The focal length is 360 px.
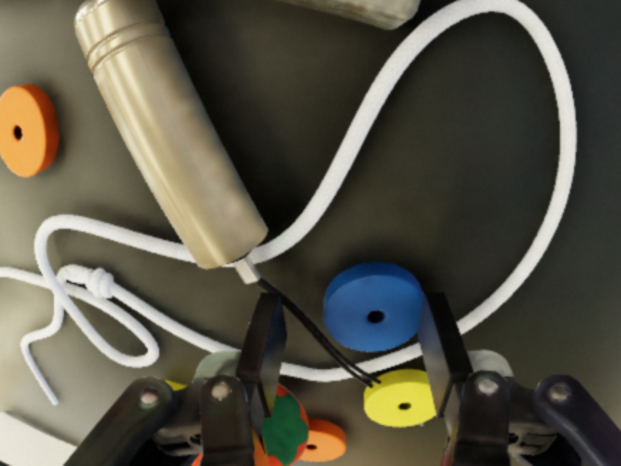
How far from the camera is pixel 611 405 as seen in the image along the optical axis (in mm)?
159

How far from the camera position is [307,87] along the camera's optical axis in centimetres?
9.9

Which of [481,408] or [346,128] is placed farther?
[346,128]

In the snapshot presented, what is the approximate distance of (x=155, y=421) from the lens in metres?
0.073

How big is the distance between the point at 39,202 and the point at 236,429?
132 millimetres

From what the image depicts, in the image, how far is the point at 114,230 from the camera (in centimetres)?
12.2

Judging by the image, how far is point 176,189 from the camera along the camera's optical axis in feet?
0.301

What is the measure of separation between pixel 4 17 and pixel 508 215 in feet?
0.691

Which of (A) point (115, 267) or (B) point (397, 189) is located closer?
(B) point (397, 189)

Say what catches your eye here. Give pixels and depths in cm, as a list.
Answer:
- metal cylinder [149,97]: 8.2 cm
- small orange disc [19,117]: 10.3 cm
- white cord [476,3]: 7.6 cm
- small blue disc [395,296]: 11.7 cm

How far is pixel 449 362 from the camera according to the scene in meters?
0.086

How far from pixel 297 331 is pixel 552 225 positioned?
0.103 m

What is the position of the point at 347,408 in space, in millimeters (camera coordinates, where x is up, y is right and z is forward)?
(-86, 16, 164)

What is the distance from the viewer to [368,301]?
11.8cm

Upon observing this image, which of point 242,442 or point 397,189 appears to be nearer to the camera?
point 242,442

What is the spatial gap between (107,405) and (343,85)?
0.238m

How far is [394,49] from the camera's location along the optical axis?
0.090m

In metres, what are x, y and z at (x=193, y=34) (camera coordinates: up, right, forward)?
(0.058, -0.036, 0.094)
